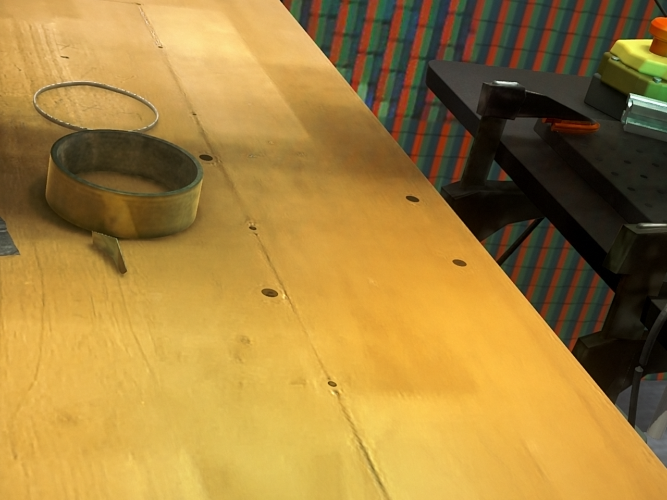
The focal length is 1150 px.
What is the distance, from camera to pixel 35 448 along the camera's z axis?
0.436 metres

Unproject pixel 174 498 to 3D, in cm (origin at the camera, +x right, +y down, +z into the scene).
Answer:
(-5.9, 9.3, 42.9)

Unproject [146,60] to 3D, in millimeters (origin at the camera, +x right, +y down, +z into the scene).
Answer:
(-137, -139, 841)

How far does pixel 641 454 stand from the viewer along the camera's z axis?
524 millimetres

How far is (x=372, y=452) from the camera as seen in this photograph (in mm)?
481

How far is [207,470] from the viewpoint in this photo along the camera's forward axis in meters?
0.447

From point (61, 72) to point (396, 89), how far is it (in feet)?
2.887

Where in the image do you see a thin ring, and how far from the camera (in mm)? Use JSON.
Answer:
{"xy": [148, 128], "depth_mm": 725}

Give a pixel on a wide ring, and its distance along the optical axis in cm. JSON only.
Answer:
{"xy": [140, 153], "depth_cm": 65.8}

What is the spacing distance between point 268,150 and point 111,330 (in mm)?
252

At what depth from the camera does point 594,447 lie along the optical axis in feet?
1.710

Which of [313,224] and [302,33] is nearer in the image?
[313,224]

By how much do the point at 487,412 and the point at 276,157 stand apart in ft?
0.887

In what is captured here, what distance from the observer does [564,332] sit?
6.380 ft

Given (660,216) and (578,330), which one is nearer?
(660,216)

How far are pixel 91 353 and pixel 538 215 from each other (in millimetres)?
522

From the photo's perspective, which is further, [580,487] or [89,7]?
[89,7]

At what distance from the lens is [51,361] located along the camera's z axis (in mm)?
488

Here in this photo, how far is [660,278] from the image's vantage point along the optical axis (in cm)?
70.7
